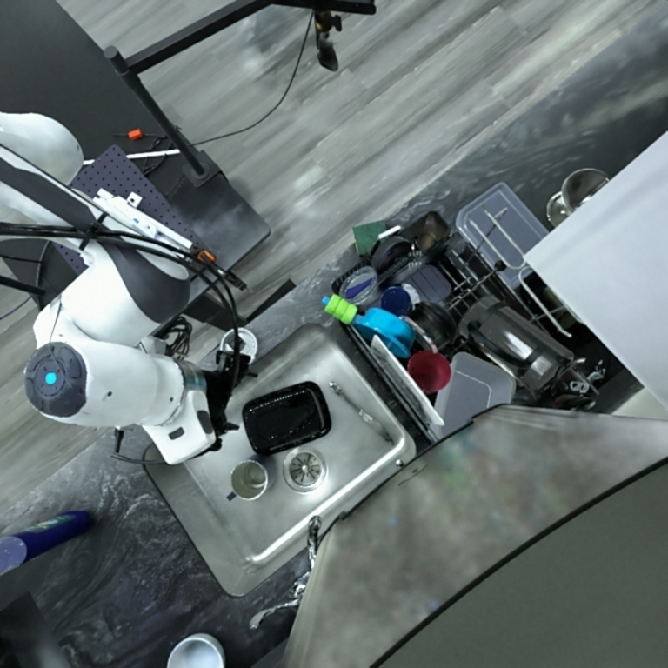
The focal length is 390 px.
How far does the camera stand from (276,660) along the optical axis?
76.0 centimetres

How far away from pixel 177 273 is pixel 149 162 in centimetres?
83.4

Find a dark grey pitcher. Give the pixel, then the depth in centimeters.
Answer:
(525, 357), 66.3 centimeters

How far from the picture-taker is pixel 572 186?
2.784 feet

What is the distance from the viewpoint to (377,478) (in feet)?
3.158

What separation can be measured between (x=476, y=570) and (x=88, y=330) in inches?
16.47

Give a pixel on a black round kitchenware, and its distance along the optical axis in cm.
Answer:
(436, 317), 68.1 cm

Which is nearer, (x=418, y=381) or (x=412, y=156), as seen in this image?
(x=418, y=381)

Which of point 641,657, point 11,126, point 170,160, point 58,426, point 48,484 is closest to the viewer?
point 641,657

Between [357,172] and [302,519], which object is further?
[357,172]

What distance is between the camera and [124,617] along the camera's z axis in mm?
856

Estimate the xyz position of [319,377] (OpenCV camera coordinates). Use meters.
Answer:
(-0.038, 0.117, 1.040)

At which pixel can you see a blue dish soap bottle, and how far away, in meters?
[73, 524], 0.826 meters

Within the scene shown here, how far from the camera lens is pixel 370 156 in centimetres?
190.7

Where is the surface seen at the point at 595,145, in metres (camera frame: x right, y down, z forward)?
(0.616, -0.444, 0.922)

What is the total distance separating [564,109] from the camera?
94.2 cm

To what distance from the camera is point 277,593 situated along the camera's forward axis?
0.836m

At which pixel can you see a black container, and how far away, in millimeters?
(286, 408), 984 millimeters

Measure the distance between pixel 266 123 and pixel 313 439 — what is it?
1.674 m

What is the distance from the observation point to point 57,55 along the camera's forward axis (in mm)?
1165

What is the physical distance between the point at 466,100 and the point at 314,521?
2.040 metres
